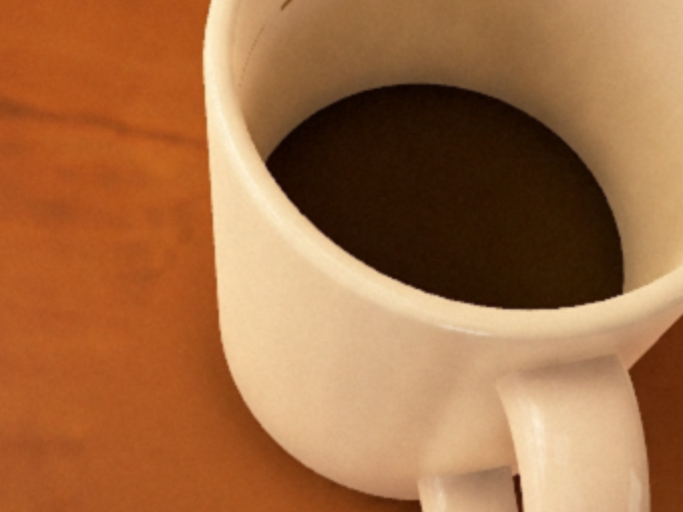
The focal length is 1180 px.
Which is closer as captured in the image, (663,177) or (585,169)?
(663,177)

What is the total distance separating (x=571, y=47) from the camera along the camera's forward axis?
0.209 meters

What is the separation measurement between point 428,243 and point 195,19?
0.093m

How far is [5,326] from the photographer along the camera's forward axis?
0.242m

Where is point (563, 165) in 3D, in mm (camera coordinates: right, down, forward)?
(43, -18, 228)

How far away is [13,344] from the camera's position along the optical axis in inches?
9.48

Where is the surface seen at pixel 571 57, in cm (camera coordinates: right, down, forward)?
(4.1, -3.6, 21.1)

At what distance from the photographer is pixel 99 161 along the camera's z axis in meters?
0.259

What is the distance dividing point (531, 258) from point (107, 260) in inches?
3.56

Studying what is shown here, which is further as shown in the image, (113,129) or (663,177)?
(113,129)

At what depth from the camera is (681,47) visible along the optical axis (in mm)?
185

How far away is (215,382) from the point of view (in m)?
0.241

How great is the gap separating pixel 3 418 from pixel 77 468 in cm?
1.8

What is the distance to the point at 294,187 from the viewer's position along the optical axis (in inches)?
8.71

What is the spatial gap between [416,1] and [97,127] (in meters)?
0.089

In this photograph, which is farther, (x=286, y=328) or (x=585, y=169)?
(x=585, y=169)

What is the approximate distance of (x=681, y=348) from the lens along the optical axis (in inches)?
9.93

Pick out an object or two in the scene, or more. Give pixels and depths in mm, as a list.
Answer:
- white coffee mug [436,169]: 225 mm
